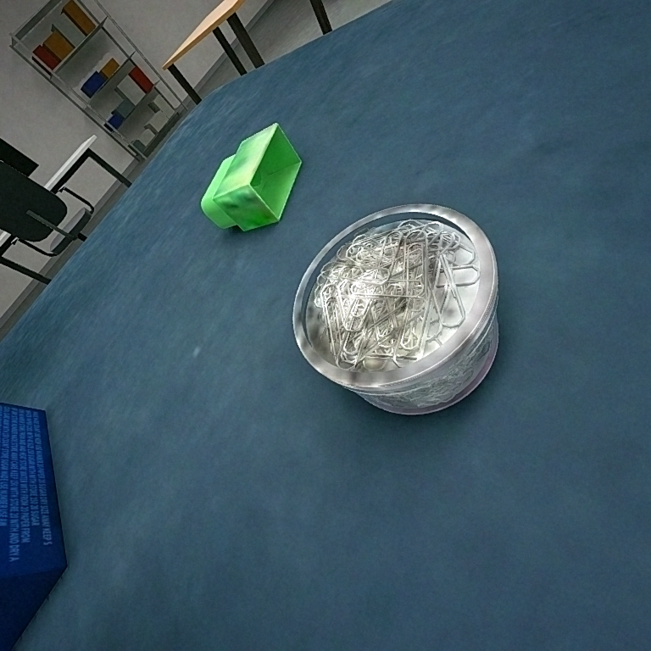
the green hollow block at (247, 194) camera depth	18.0 centimetres
the point at (62, 310) depth (from camera)	37.1 centimetres
camera-to-point at (124, 505) distance	14.5 centimetres
depth at the point at (616, 503)	6.4 centimetres
the point at (559, 536) distance from viewpoint	6.6 centimetres
the green hollow block at (247, 194) distance from the point at (451, 342)	16.4 centimetres
lens-to-point at (550, 461) distance	7.3 centimetres
measured depth of the point at (456, 598)	7.0 centimetres
